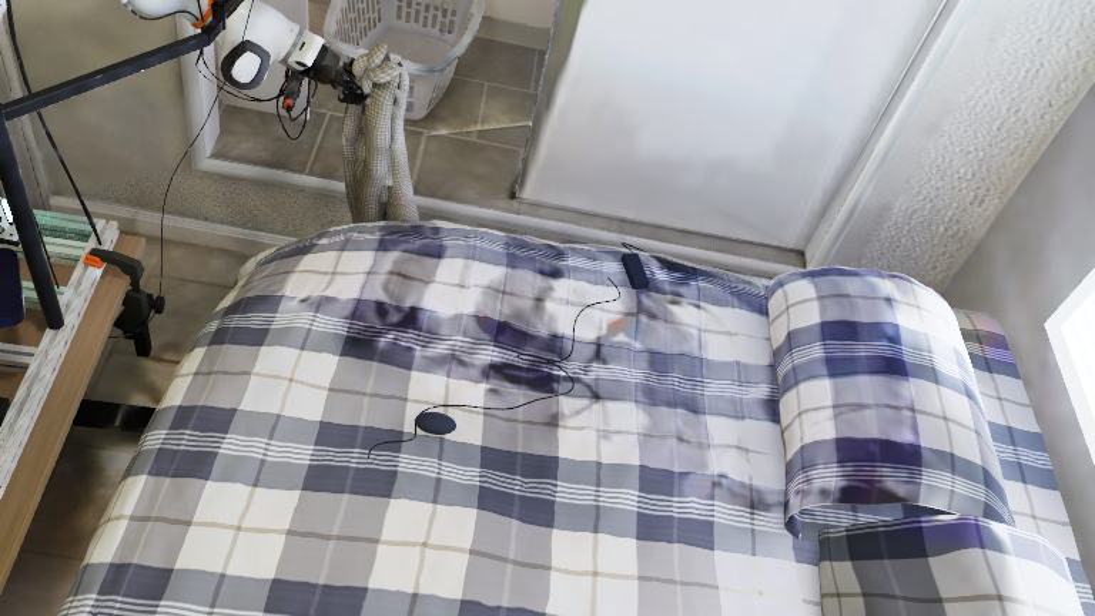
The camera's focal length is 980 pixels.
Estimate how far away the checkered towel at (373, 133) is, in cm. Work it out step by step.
Real size: about 14.0 cm
Endpoints: (342, 136), (403, 132)
Size in the image = sqrt((403 - 342)^2 + (136 - 132)^2) = 61 px
Depth = focal length * real size / size in the image = 980 * 14.0 / 61 = 224.9 cm
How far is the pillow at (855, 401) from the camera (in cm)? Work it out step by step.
Real size: about 42.5 cm
Endpoints: (780, 407), (979, 392)
Size in the image = sqrt((979 - 780)^2 + (407 - 392)^2) = 200 px
Depth = focal length * real size / size in the image = 980 * 42.5 / 200 = 208.2 cm
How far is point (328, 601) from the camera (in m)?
1.67
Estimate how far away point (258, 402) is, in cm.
190.3
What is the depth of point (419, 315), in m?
2.10
